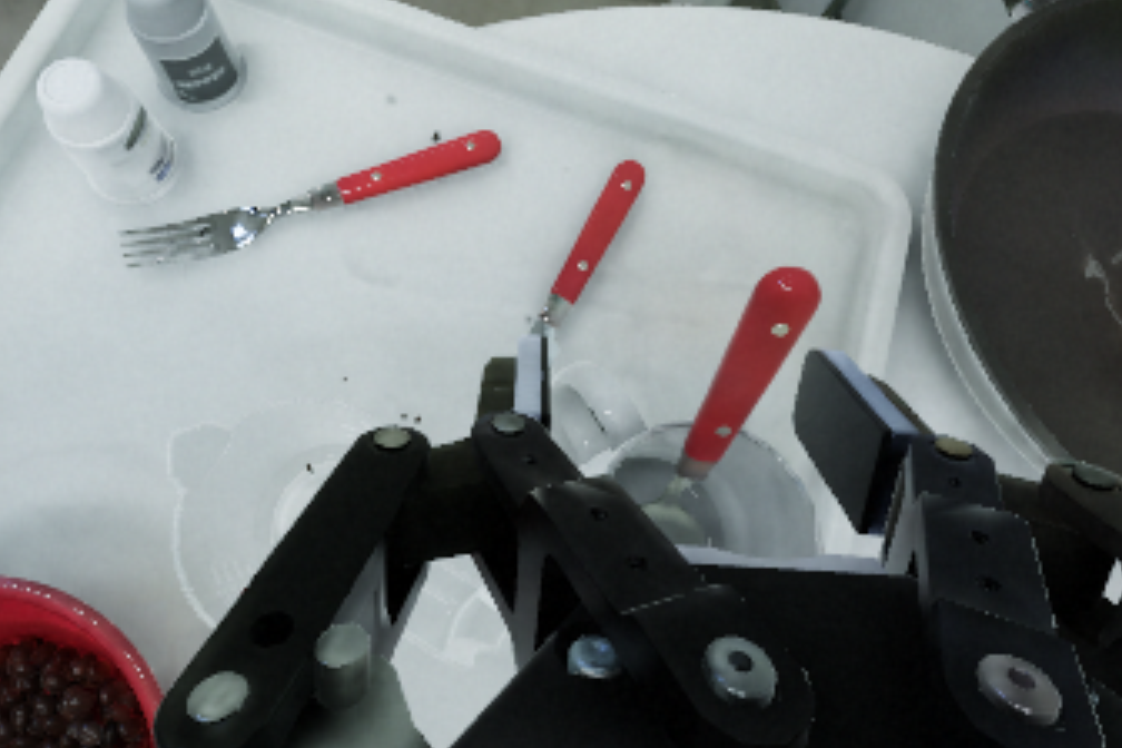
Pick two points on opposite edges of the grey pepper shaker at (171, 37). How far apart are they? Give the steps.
Real size ≈ 3.9 cm
Opposite edges: (143, 54), (216, 12)
Apparent size = √((216 - 143)² + (54 - 12)²) = 84 px
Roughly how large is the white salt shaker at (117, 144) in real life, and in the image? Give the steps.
Real size ≈ 7.7 cm
Opposite edges: (46, 68), (166, 196)
Apparent size = √((166 - 46)² + (196 - 68)²) = 175 px
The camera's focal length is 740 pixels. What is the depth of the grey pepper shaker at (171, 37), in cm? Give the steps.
Depth = focal length × real size / apparent size = 740 × 3.9 / 84 = 34.4 cm
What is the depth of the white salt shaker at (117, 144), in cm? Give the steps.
Depth = focal length × real size / apparent size = 740 × 7.7 / 175 = 32.6 cm
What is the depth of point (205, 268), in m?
0.358
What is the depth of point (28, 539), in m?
0.316
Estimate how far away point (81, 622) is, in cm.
26.1
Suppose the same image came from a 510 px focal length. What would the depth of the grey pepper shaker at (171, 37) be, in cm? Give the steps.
Depth = focal length × real size / apparent size = 510 × 3.9 / 84 = 23.7 cm
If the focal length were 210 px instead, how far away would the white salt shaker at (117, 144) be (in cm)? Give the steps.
Depth = focal length × real size / apparent size = 210 × 7.7 / 175 = 9.2 cm
